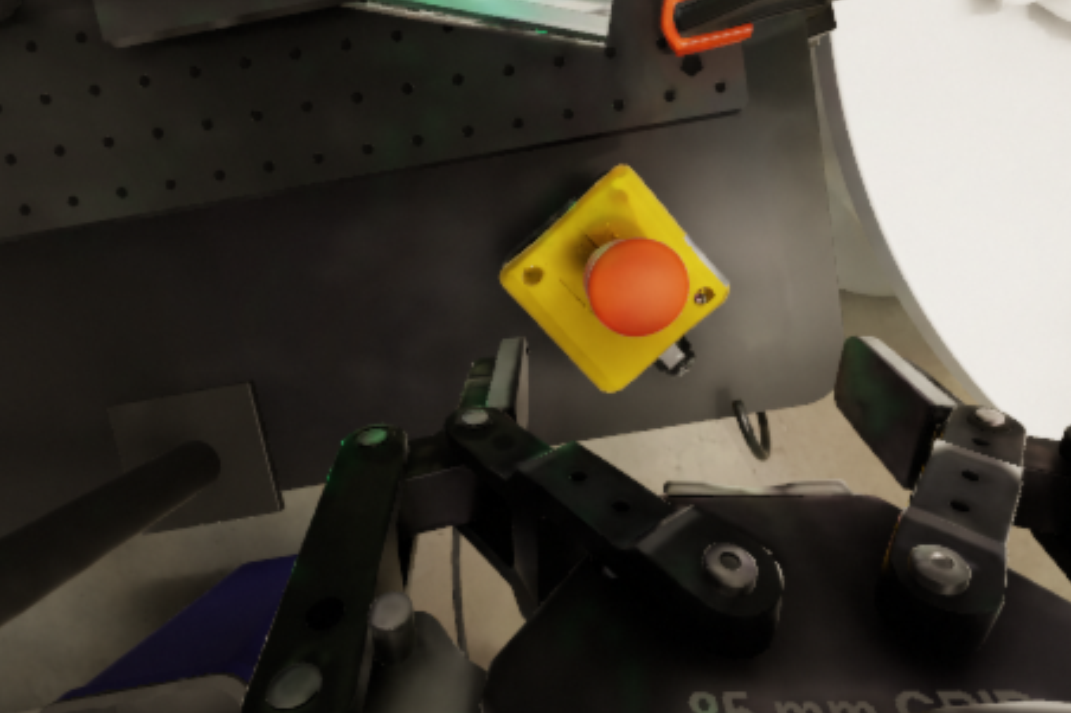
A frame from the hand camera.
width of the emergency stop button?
103 millimetres
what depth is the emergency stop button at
211 millimetres
